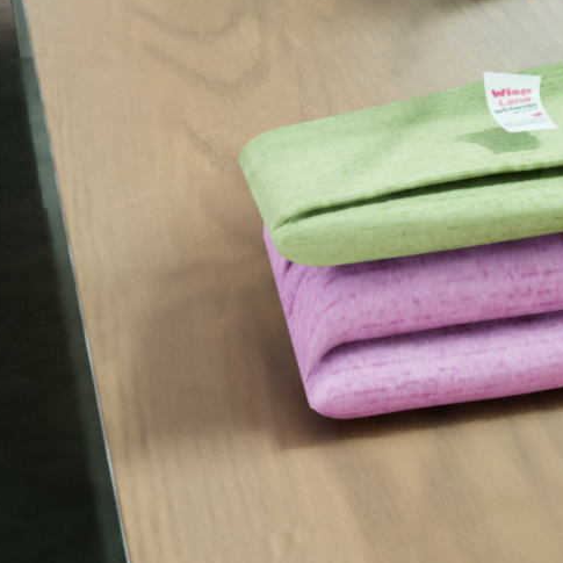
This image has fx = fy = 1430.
In the comparison between the surface at x=106, y=510 and the surface at x=361, y=427, the closer to the camera is the surface at x=361, y=427.
In camera coordinates, the folded green cloth at pixel x=372, y=183 has a depth of 48.0 centimeters.
Measured from the camera, the farther of the surface at x=206, y=359 and the surface at x=411, y=549 is the surface at x=206, y=359.
